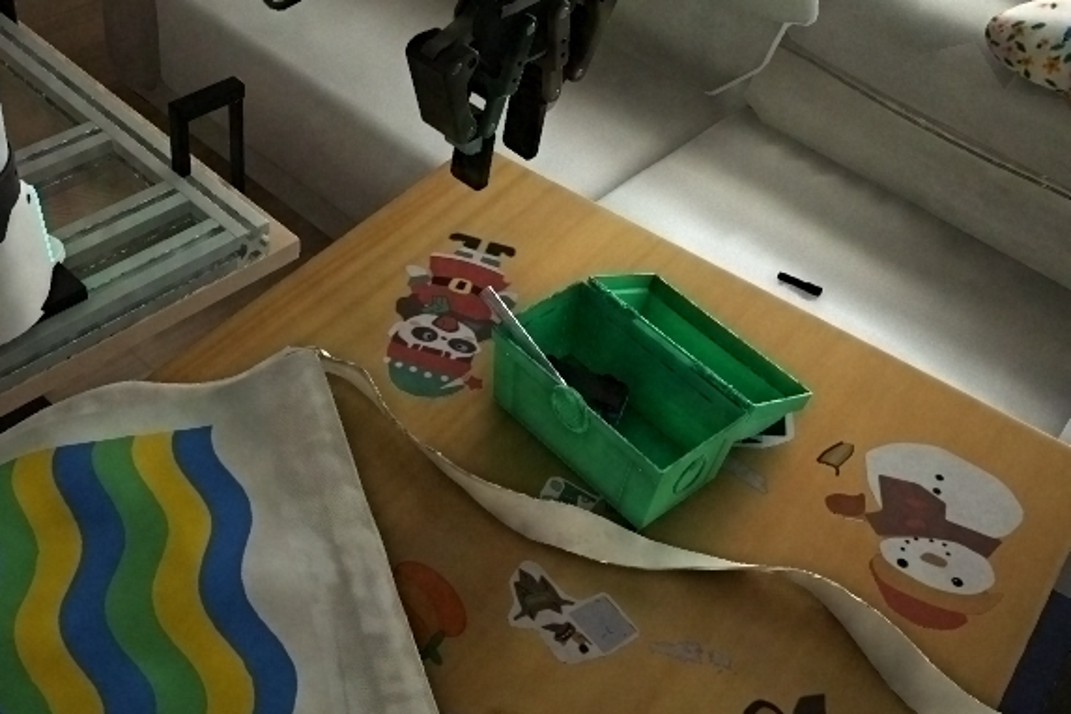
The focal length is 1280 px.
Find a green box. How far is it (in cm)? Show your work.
Position in the image: (692, 410)
Opposite edges: (545, 298), (723, 459)
Size in pixels = √((723 - 545)² + (459 - 298)²) = 240 px
Actual size ≈ 14.3 cm
Depth = focal length · actual size / size in pixels = 1280 · 14.3 / 240 = 76.3 cm
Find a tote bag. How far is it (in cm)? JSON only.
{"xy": [257, 514], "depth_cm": 70.7}
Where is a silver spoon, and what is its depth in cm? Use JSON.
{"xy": [533, 352], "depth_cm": 75.6}
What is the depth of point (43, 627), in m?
0.64
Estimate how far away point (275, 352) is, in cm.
80.9
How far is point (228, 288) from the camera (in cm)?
118.1
